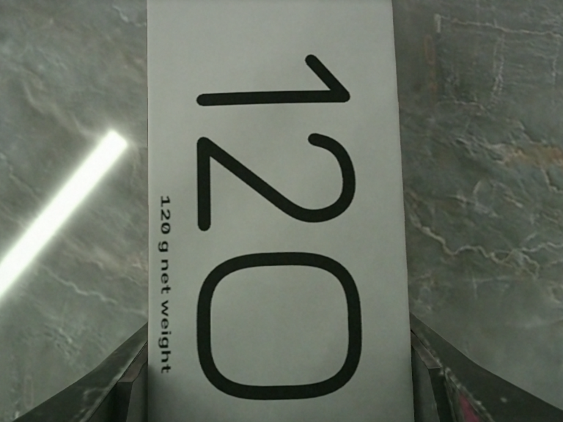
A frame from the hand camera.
**Question:** what depth is the spot at (x=261, y=22) at
In cm, please. Round it.
**Answer:** About 12 centimetres

**Question:** what depth is the spot at (x=533, y=398) at
In cm, please. Round it.
**Answer:** About 9 centimetres

**Question:** what depth is the spot at (x=453, y=393) at
In cm, please. Round it.
**Answer:** About 9 centimetres

**Question:** what depth is the spot at (x=108, y=168) at
In cm, please. Round it.
**Answer:** About 22 centimetres

**Question:** what depth is the spot at (x=234, y=272) at
In cm, please. Round it.
**Answer:** About 11 centimetres

**Question:** what depth is the spot at (x=174, y=206) at
In cm, please. Round it.
**Answer:** About 11 centimetres

